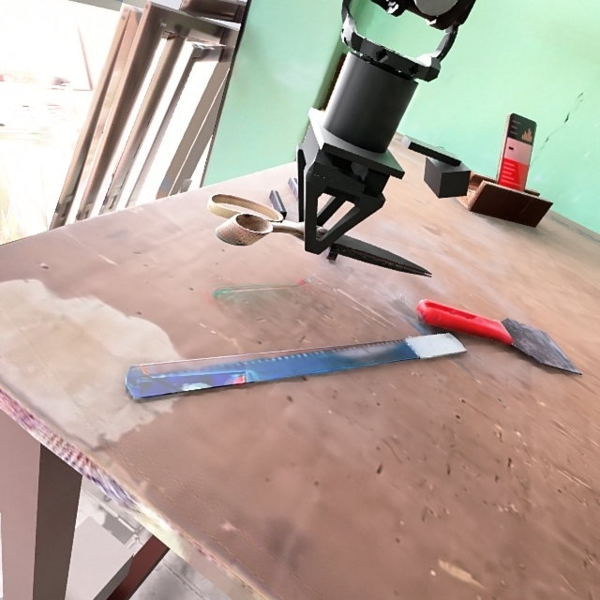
If I drew a straight line from the point at column 79, row 170 to the brown phone stand at column 526, row 207, how long would it be?
46.5 inches
The brown phone stand at column 526, row 207 — depth?
34.9 inches
I'm trying to figure out if the point at column 430, row 304 or the long flat blue strip at column 190, row 371 is closer to the camera. Which?
the long flat blue strip at column 190, row 371
Which of these two is further from the camera: the scissors at column 256, row 226, the red handled scraper at column 531, row 337?
the red handled scraper
whats closer to the camera the smartphone at column 506, row 172 or the point at column 79, row 170
the smartphone at column 506, row 172
